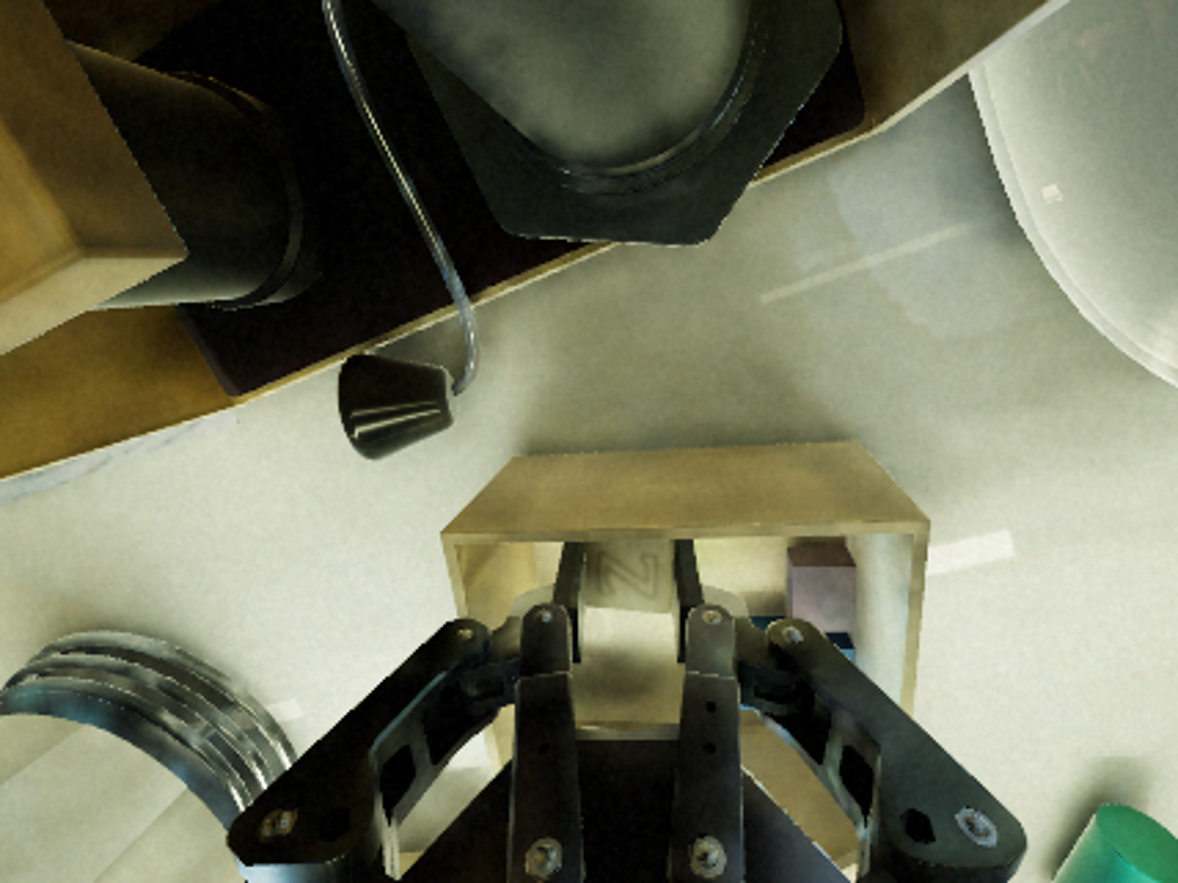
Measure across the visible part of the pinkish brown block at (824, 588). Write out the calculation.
Physical size ≈ 2.4 cm
Endpoints: (784, 588), (855, 588)
Size in pixels = 855 - 784 = 71 px
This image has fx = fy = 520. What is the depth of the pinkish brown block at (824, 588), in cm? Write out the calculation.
Distance = focal length * physical size / size in pixels = 520 * 2.4 / 71 = 17.6 cm
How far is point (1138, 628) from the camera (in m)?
0.197
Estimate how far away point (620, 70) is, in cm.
7.5
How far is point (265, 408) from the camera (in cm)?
21.4
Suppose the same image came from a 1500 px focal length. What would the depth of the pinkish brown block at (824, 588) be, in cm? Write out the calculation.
Distance = focal length * physical size / size in pixels = 1500 * 2.4 / 71 = 50.7 cm
